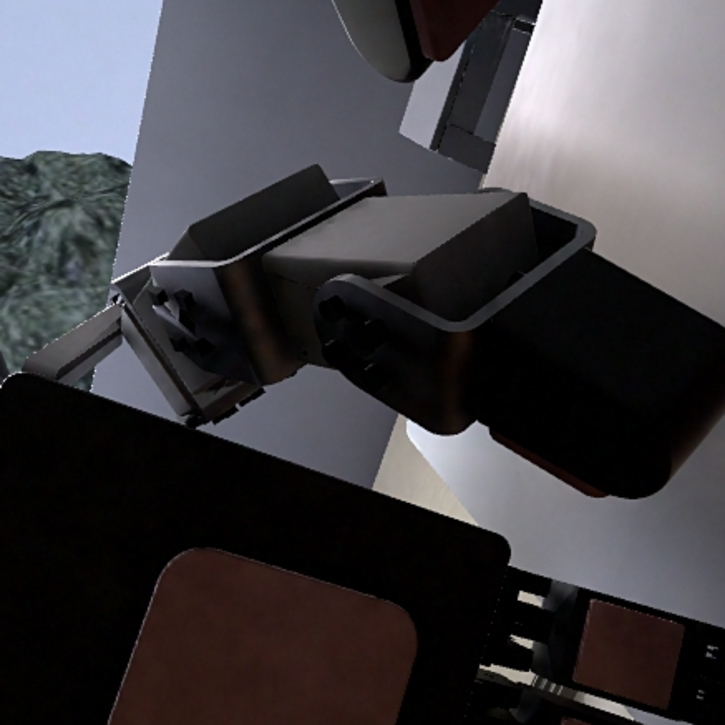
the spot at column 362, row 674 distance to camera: 17.2 cm
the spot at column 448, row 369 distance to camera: 9.9 cm
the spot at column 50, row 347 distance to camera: 18.2 cm
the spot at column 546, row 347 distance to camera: 9.4 cm
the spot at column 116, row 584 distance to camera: 16.1 cm
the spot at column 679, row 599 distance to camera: 36.5 cm
